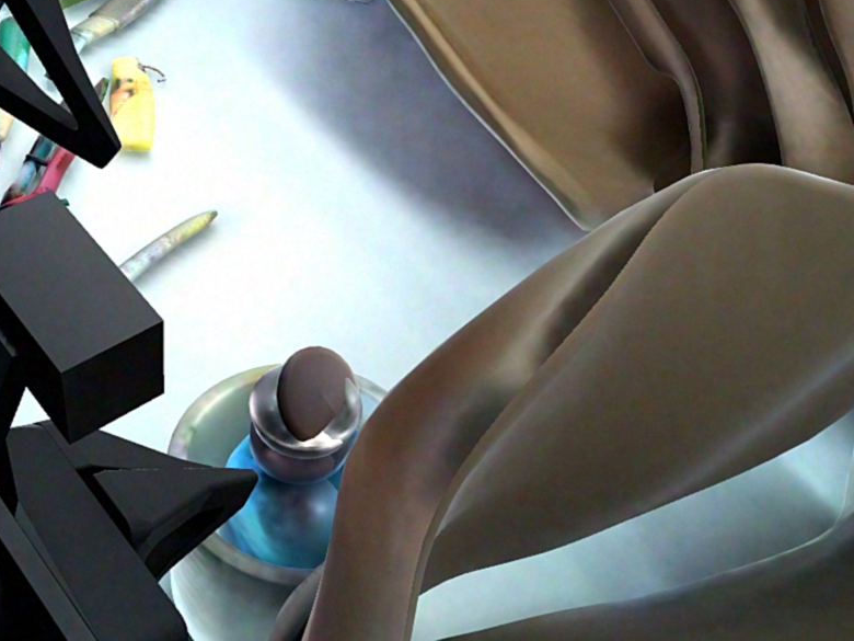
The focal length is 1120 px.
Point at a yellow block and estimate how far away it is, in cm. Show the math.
Position in the image: (133, 122)
Edges: (109, 102), (154, 105)
Apparent span = sqrt((154 - 109)^2 + (105 - 102)^2) = 45 px
Real span: about 2.4 cm
Distance = focal length * real span / apparent span = 1120 * 2.4 / 45 = 59.7 cm
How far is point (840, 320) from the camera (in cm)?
30.8
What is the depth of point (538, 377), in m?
0.23
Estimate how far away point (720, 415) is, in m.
0.31
